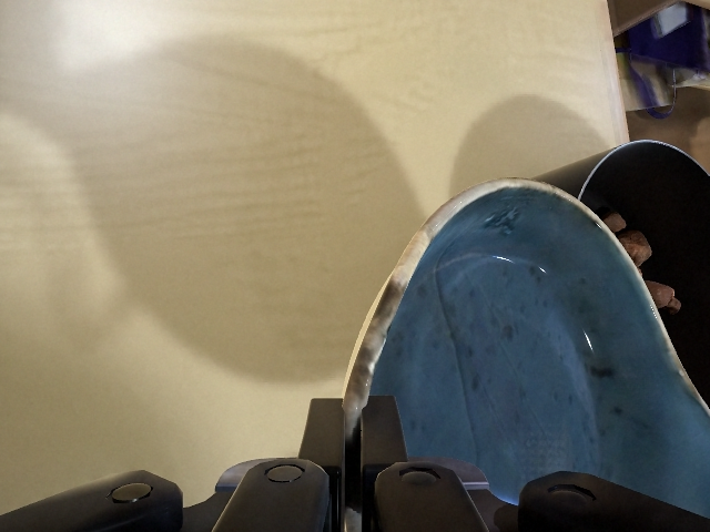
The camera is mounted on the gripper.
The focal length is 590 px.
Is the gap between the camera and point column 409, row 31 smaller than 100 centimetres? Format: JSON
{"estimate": true}
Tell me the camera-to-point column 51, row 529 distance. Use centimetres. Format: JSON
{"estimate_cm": 6.4}
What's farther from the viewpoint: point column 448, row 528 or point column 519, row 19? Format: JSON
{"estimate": "point column 519, row 19"}
